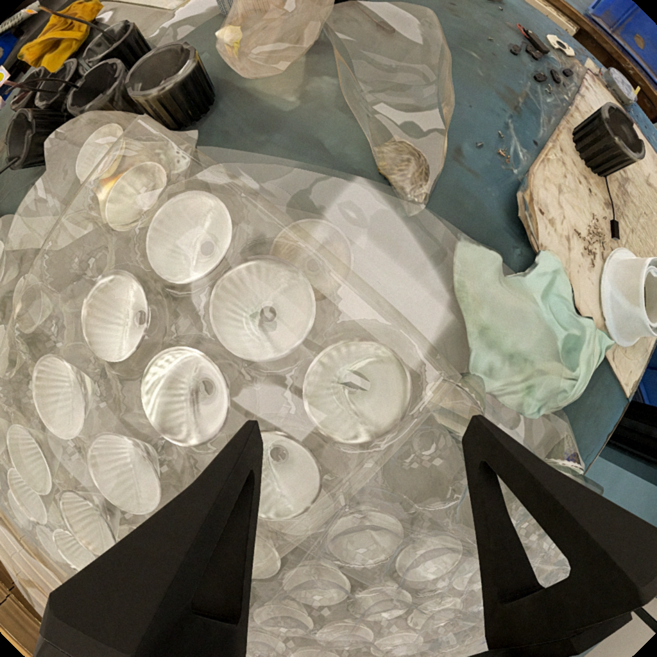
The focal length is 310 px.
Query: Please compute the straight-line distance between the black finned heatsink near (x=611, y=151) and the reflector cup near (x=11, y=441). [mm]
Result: 518
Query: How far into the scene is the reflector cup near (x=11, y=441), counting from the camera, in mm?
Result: 116
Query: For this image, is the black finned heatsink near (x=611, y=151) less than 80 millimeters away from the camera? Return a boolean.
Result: false
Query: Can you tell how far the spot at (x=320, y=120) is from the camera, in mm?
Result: 200
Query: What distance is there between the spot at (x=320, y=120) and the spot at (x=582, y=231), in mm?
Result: 243
